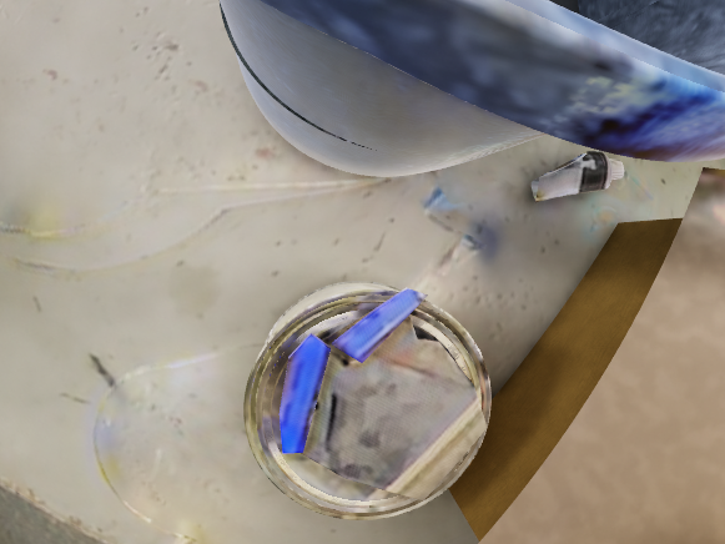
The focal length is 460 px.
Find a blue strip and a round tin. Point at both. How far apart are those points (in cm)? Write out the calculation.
Blue strip: at (293, 426), depth ~ 25.0 cm
Round tin: at (327, 302), depth ~ 26.3 cm
Difference in the image plane ~ 7.4 cm
Depth difference = 26.3 - 25.0 = 1.3 cm
Straight-line distance = sqrt(difference in the image plane**2 + depth difference**2) = sqrt(7.4**2 + 1.3**2) = 7.5 cm
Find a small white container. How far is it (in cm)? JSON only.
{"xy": [574, 174], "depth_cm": 33.8}
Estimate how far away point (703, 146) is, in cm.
7.4
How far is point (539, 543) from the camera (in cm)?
18.1
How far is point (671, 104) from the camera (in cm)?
6.1
